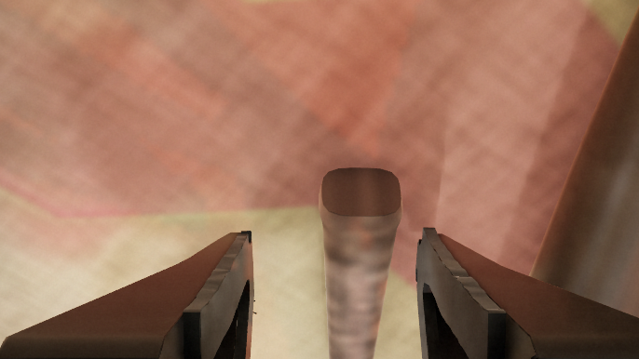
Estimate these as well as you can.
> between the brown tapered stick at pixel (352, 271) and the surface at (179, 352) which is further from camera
brown tapered stick at pixel (352, 271)
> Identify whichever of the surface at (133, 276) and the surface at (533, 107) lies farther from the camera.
surface at (133, 276)
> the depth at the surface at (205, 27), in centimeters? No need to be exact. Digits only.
16
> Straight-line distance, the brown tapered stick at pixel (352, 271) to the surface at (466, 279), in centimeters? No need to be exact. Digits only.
5
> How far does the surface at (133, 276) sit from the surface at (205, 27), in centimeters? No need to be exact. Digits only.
7
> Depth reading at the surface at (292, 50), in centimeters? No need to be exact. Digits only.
16
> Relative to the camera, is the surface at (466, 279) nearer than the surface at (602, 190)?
Yes
